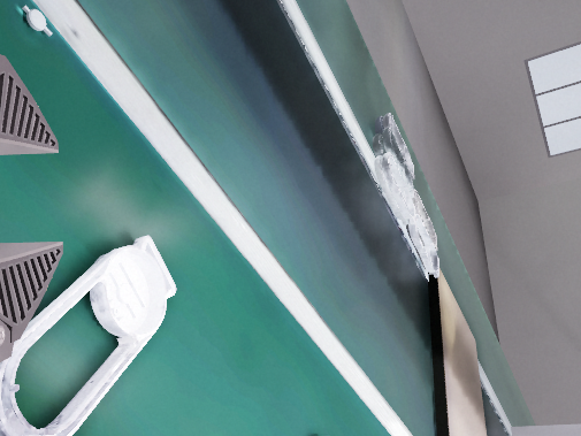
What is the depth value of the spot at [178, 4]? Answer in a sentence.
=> From the look of it, the spot at [178, 4] is 554 millimetres from the camera.
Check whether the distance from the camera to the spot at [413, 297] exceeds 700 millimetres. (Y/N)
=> Y.
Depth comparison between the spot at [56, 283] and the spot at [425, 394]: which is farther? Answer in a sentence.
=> For the spot at [56, 283] versus the spot at [425, 394], the deeper object is the spot at [425, 394].
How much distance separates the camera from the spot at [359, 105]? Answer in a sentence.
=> The z-distance from the camera to the spot at [359, 105] is 1105 millimetres.
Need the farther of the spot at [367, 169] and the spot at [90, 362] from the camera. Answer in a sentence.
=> Ranking the spot at [367, 169] and the spot at [90, 362] by depth, the farther comes out as the spot at [367, 169].
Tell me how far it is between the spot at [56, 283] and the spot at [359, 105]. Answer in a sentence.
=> The distance of the spot at [56, 283] from the spot at [359, 105] is about 864 millimetres.
